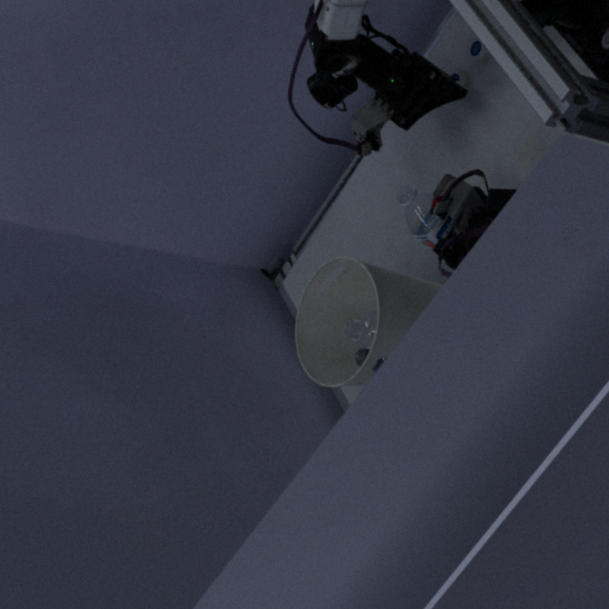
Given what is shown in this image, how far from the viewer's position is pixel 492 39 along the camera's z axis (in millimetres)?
1028

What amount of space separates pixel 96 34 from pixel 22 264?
380mm

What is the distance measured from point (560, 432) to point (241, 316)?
4.714 ft

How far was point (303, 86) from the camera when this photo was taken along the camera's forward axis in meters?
2.529

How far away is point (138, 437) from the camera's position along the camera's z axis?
7.240 ft

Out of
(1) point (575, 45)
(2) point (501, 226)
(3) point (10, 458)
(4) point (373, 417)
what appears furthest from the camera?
(1) point (575, 45)

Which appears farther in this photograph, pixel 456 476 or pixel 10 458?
pixel 10 458

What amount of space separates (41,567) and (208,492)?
364 millimetres

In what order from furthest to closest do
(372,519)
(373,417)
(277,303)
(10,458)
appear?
(277,303) > (10,458) > (372,519) > (373,417)

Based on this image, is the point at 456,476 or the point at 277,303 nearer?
the point at 456,476

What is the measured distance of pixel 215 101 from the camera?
2479mm

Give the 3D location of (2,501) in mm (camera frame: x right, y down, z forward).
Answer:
(-388, 254, 1946)

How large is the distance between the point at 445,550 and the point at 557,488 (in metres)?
0.313

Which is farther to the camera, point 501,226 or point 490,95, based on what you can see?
point 490,95

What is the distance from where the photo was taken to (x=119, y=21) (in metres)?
2.305

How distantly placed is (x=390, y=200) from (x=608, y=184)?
1.502 meters

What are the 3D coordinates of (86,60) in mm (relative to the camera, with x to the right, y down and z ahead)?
(-332, -372, 2329)

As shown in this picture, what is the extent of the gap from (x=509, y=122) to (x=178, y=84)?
0.534 meters

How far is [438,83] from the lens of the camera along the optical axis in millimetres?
2219

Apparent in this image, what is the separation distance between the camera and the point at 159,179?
2.544 m

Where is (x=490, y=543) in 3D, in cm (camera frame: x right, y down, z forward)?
(12.7, 16.4, 101.8)

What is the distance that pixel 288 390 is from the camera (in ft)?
8.291

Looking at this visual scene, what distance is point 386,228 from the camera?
251.7 cm
